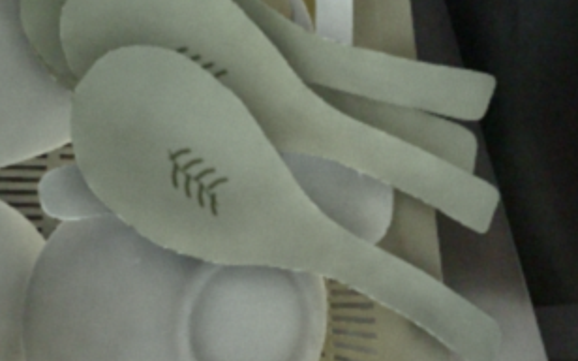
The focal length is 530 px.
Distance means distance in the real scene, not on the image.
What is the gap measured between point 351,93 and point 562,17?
6.17 inches

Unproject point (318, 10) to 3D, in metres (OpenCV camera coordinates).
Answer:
(0.012, -0.071, 0.217)

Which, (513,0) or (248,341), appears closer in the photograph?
(248,341)

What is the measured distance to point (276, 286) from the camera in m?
0.187

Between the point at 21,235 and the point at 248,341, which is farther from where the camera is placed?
the point at 21,235

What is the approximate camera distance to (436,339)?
18.8cm

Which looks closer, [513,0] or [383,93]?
[383,93]

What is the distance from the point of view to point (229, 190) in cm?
18.1

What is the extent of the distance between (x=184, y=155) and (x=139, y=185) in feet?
0.064

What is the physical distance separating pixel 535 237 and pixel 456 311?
0.167 metres

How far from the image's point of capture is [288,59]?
20.1cm

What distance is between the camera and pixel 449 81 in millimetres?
202

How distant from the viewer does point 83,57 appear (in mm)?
160

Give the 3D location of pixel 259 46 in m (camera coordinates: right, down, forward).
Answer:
(-0.010, -0.048, 0.190)

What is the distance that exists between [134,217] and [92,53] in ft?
0.172

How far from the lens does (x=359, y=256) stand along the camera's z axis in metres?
0.180

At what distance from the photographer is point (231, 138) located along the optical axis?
0.586ft
